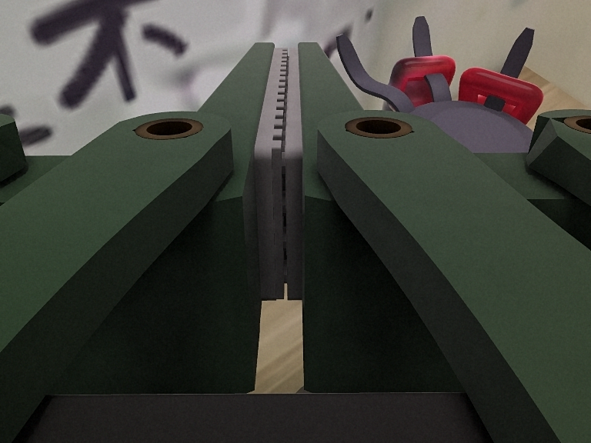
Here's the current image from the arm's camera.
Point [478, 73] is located 0.073 metres from the end effector's fingertips.
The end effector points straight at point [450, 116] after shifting 0.049 metres to the right and 0.014 metres down.
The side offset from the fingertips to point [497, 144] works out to 0.061 metres to the right.
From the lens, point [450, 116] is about 0.150 metres away.
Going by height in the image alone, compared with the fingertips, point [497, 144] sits lower.
